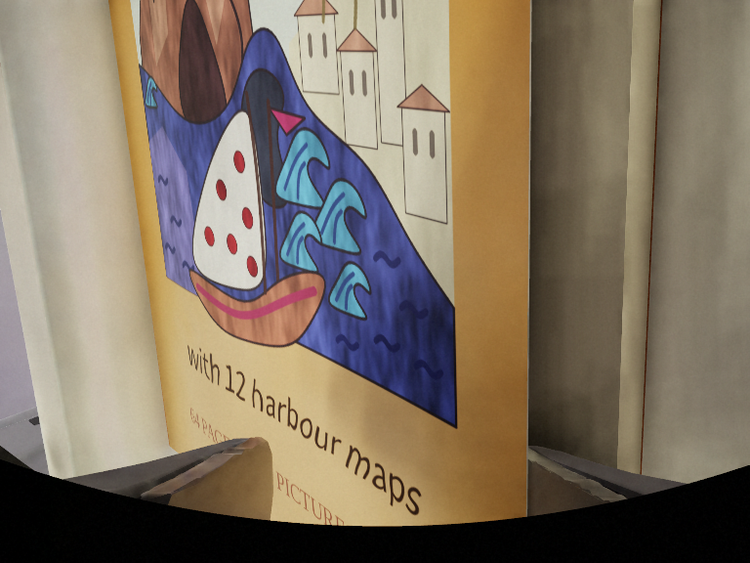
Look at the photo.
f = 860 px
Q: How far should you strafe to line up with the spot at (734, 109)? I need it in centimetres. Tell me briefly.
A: Should be 4.2 cm to the right.
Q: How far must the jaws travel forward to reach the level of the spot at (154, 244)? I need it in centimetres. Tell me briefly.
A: 7.5 cm ahead.
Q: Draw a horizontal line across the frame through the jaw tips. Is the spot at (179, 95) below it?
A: No.
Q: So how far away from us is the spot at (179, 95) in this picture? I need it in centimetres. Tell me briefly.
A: Close to 16.7 cm.
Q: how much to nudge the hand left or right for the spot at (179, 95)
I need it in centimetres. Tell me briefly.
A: About 3.9 cm to the left.
